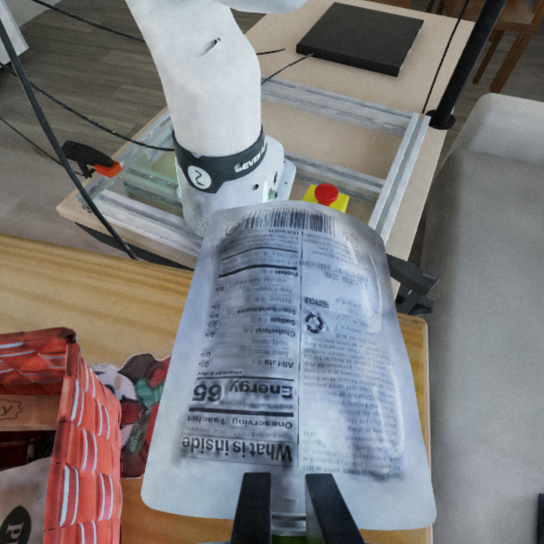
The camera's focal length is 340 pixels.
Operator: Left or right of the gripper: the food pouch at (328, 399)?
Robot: right
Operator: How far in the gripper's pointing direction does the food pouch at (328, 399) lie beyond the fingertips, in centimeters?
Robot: 0.8 centimeters
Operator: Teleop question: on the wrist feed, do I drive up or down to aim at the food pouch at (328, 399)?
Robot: up
